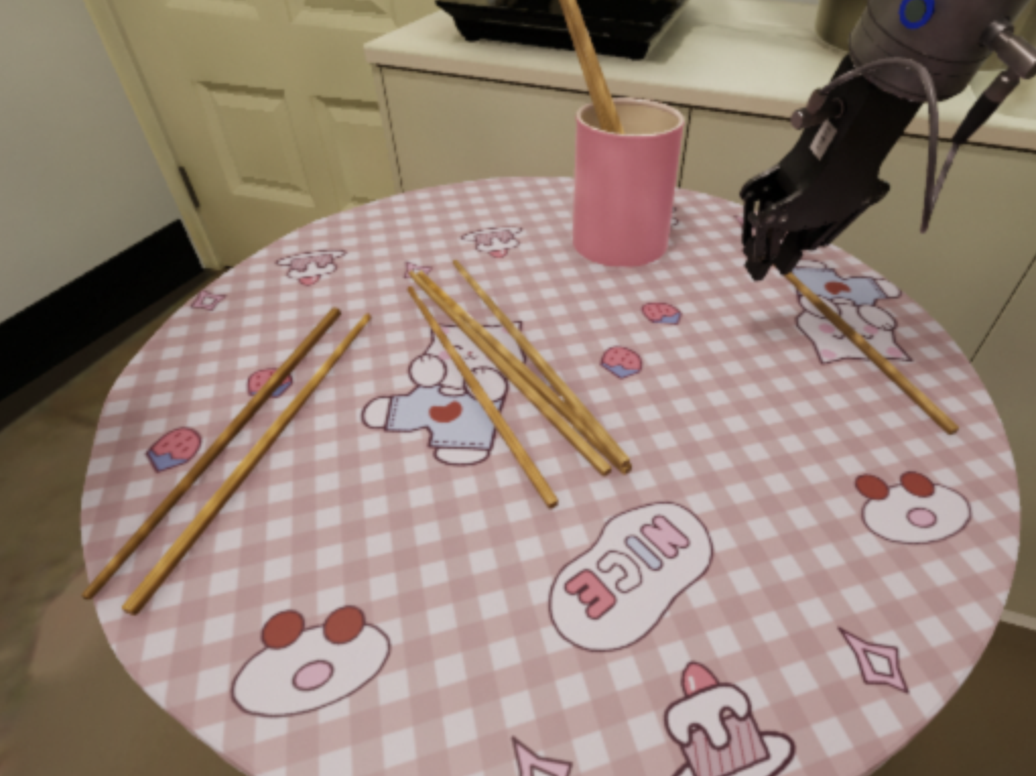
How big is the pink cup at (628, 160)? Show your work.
Real span ≈ 13.8 cm
Edges: (625, 267), (630, 97)
Span in pixels = √((630 - 625)² + (267 - 97)²) = 170 px
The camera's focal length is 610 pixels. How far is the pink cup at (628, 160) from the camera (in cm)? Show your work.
Distance = focal length · real span / span in pixels = 610 · 13.8 / 170 = 49.5 cm
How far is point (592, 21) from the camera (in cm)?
69.0
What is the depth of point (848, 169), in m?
0.33
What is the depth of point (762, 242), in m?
0.36
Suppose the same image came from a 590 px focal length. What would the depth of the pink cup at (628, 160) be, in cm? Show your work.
Distance = focal length · real span / span in pixels = 590 · 13.8 / 170 = 47.9 cm
